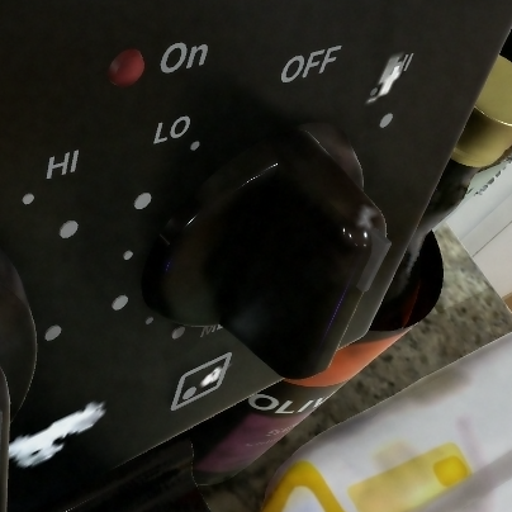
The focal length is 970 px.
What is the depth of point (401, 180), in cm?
22.2
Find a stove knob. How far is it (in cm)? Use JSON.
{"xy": [292, 249], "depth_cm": 17.6}
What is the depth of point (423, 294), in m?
0.36
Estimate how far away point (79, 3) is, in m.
0.12
